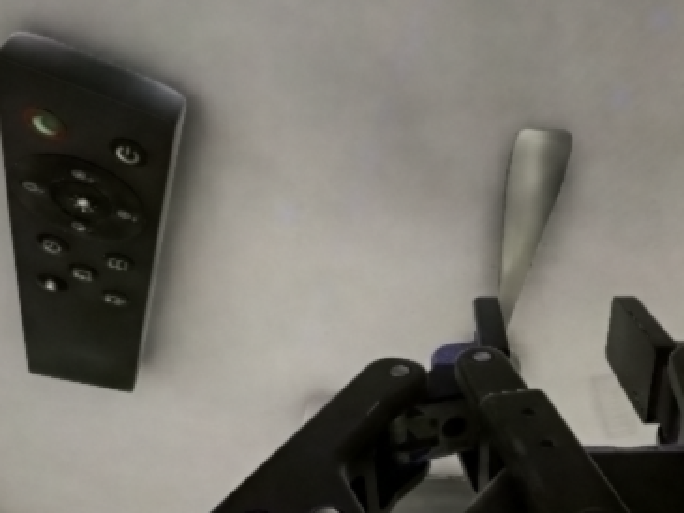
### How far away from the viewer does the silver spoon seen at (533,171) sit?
around 16.6 cm

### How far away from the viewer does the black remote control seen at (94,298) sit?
around 21.4 cm

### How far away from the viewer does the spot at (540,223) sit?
around 17.7 cm

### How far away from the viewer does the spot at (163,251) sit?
around 21.7 cm

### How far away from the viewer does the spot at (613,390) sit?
around 25.8 cm

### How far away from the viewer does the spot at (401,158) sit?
around 17.4 cm

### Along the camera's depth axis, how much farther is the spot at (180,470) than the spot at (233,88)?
around 19.9 cm

